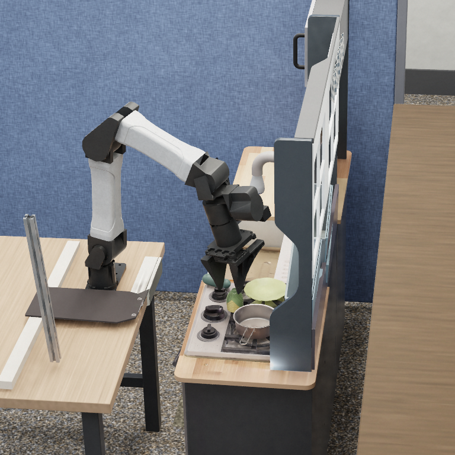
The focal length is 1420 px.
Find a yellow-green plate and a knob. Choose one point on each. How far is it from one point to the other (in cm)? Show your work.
Yellow-green plate: pixel (273, 286), depth ≈ 314.0 cm
Knob: pixel (215, 315), depth ≈ 306.3 cm
Offset across the image ≈ 14.0 cm
Depth offset = 314.0 − 306.3 = 7.7 cm
Straight-line distance = √(offset across the image² + depth offset²) = √(14.0² + 7.7²) = 16.0 cm
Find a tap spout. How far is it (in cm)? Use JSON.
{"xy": [255, 169], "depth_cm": 328.1}
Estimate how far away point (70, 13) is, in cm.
378.3
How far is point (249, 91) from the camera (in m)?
3.82
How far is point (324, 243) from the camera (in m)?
3.08
